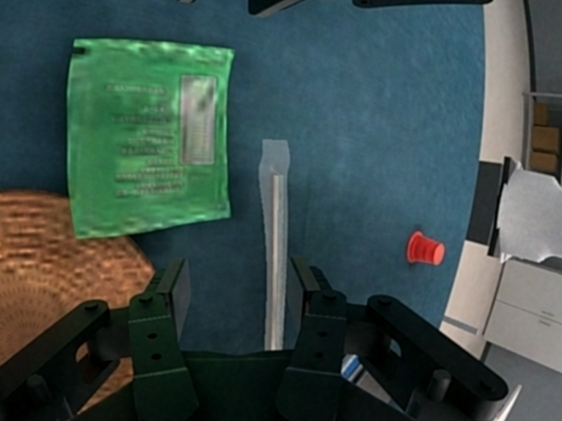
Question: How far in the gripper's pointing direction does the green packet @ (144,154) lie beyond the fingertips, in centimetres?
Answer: 2.2 cm

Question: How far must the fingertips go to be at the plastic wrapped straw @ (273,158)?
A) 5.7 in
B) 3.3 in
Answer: B)

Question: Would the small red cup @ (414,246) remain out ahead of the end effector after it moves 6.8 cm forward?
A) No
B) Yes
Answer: B)

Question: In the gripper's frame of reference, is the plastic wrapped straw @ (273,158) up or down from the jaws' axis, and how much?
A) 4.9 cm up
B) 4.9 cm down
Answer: A)

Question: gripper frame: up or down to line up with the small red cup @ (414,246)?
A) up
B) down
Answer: B)

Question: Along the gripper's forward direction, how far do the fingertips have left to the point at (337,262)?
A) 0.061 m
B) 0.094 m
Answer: B)

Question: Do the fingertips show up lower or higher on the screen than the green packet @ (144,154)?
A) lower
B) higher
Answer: A)

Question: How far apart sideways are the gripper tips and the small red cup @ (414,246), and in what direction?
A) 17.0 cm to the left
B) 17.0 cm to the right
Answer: B)

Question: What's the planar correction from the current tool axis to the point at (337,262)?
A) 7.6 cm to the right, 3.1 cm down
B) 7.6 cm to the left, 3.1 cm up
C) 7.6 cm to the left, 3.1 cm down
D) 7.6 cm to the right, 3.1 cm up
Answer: A)

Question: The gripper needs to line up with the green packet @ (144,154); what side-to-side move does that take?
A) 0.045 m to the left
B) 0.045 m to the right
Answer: A)

